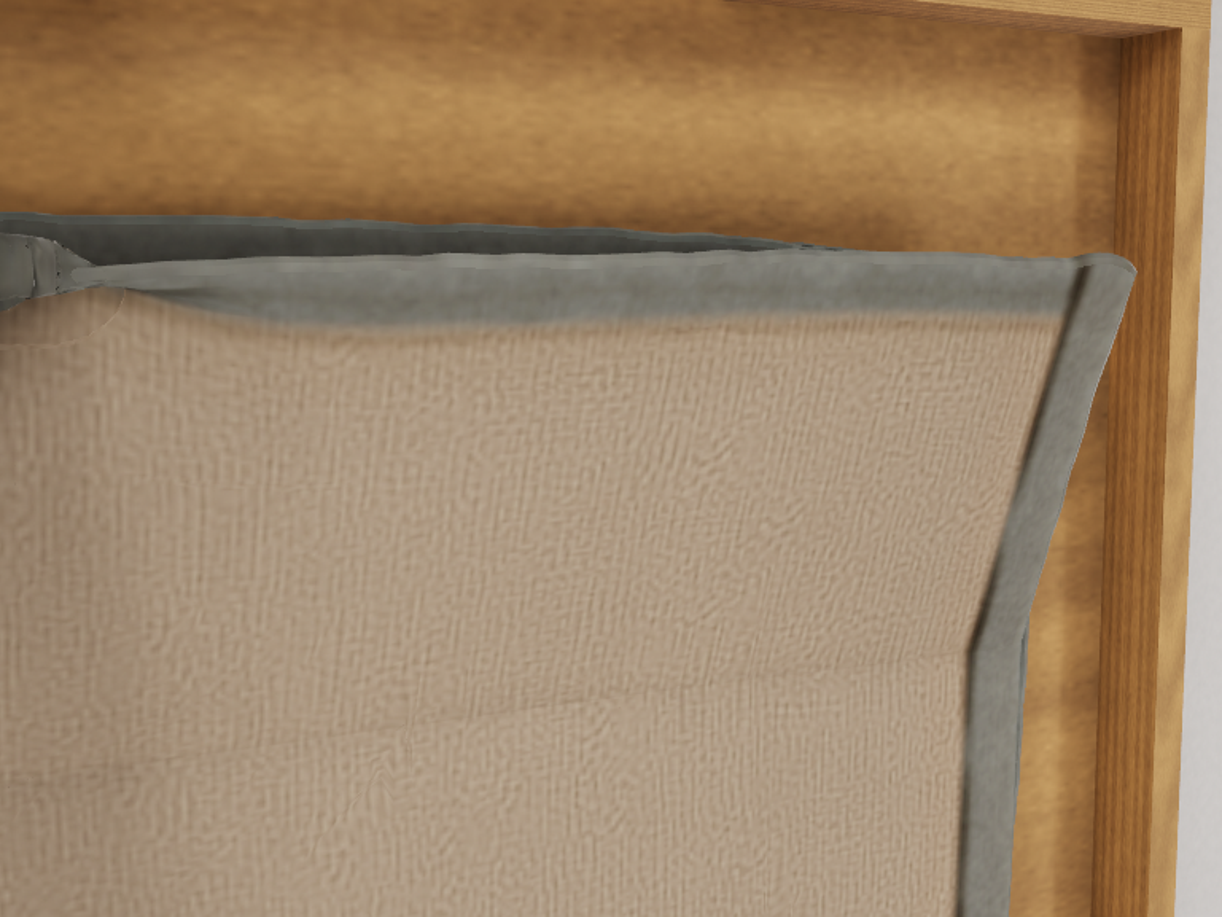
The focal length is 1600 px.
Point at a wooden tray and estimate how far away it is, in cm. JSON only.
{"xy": [1162, 360], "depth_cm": 33.2}
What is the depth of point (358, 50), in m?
0.262
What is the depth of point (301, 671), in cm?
25.0
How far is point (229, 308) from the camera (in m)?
0.218
